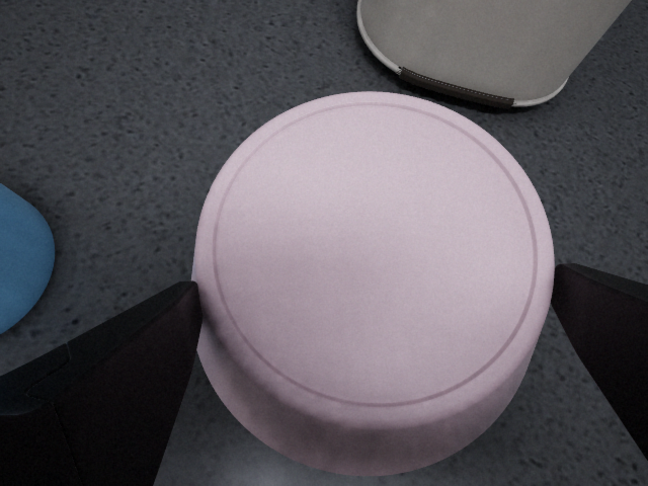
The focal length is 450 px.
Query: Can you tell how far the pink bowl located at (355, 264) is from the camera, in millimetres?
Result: Approximately 106mm.
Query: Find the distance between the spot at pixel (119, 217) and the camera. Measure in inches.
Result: About 8.3in from the camera.
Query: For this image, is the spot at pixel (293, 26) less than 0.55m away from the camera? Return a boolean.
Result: True
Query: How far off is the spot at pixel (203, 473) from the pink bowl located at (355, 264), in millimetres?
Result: Looks like 123mm.
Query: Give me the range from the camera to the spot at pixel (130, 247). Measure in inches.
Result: Estimated at 8.1in.
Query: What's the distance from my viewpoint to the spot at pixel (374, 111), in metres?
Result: Estimated at 0.121m.
